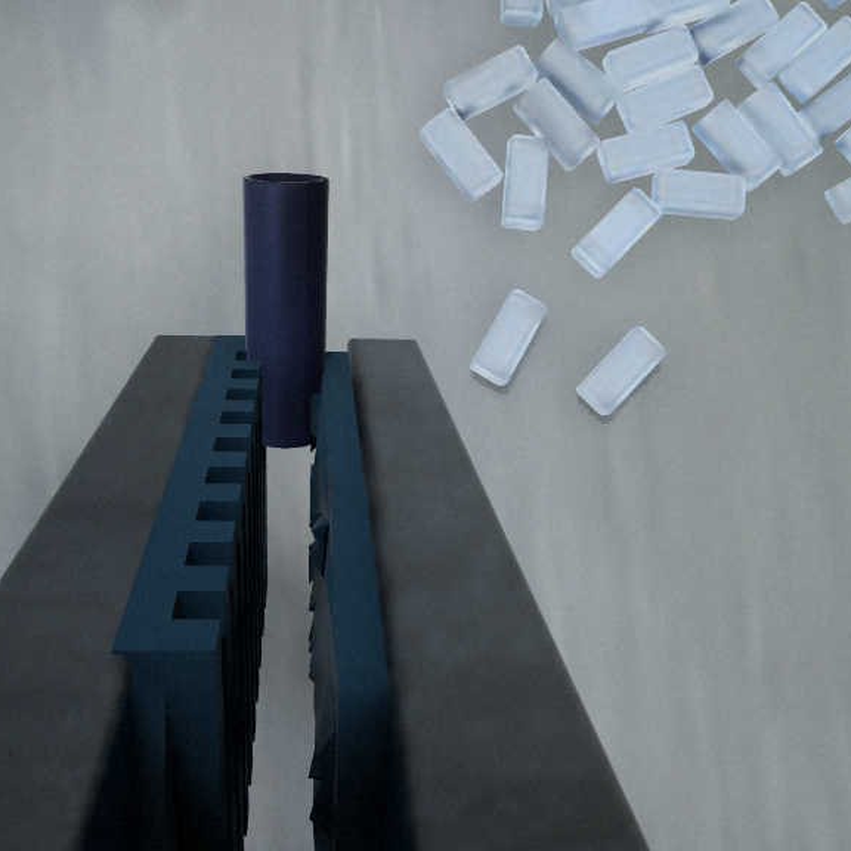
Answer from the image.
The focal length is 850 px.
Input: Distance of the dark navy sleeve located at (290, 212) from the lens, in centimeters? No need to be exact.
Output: 6 cm
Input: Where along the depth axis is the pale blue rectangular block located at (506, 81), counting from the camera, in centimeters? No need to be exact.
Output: 12 cm
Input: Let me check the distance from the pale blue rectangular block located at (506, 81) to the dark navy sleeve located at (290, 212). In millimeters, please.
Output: 74 mm
